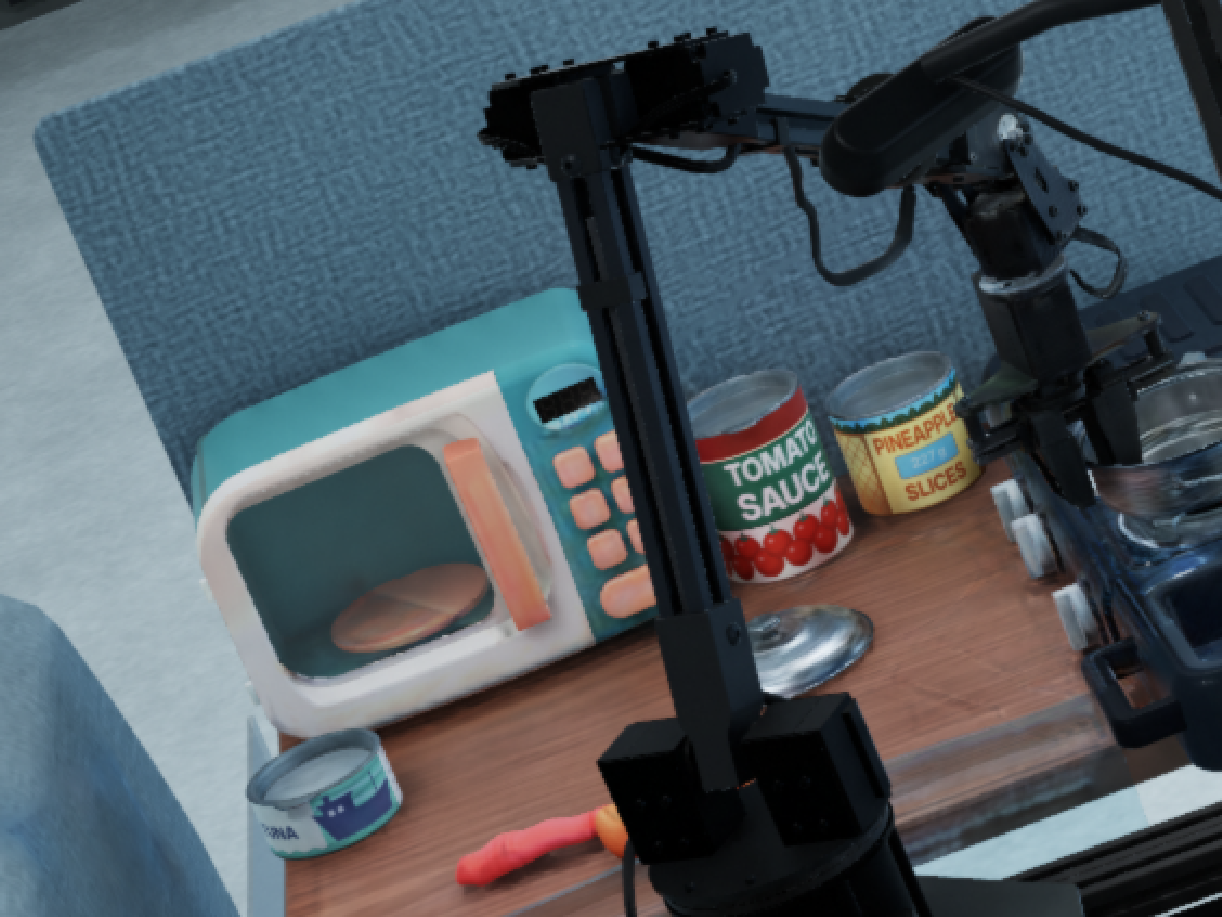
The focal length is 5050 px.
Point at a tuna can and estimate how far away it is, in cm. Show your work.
Location: (302, 788)
Edges: (260, 824), (389, 765)
Size in pixels = sqrt((389 - 260)**2 + (824 - 765)**2) = 142 px
Real size ~ 6.5 cm
Depth = focal length * real size / size in pixels = 5050 * 6.5 / 142 = 231.2 cm
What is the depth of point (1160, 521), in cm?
223.6
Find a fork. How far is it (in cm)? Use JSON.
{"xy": [531, 846], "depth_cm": 222.8}
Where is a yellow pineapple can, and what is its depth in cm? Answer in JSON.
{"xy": [911, 434], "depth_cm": 245.1}
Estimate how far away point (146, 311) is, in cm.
245.7
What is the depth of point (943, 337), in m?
2.54
